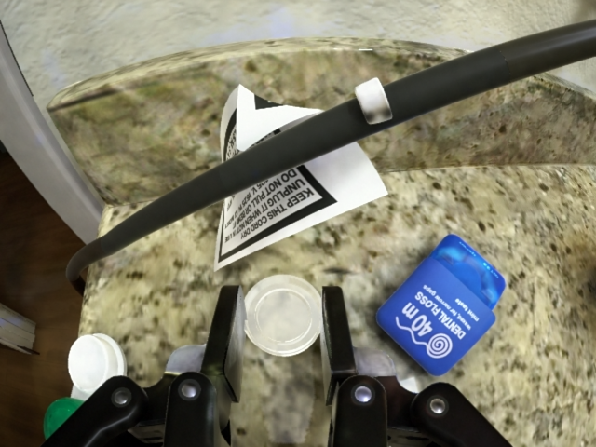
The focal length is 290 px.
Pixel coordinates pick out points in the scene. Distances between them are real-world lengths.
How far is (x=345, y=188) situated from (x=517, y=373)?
0.125 m

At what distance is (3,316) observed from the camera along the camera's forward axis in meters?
0.654

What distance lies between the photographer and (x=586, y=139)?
6.19 inches

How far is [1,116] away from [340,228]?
19.9cm

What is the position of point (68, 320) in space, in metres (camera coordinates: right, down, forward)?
(-0.952, 0.404, 0.872)

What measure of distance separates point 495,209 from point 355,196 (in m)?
0.137

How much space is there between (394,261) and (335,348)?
0.071m

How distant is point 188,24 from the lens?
9.5 centimetres

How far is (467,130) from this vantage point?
14.5cm

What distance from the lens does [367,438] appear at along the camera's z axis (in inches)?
1.90

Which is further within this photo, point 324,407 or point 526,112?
point 526,112

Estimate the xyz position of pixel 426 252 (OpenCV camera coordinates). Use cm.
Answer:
(6.5, 1.5, 13.5)

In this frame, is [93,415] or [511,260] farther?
[511,260]

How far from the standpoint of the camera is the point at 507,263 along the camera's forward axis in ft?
0.427

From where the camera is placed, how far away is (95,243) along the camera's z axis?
0.090 metres

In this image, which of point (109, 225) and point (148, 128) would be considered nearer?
point (148, 128)

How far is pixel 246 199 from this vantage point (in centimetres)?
10.3
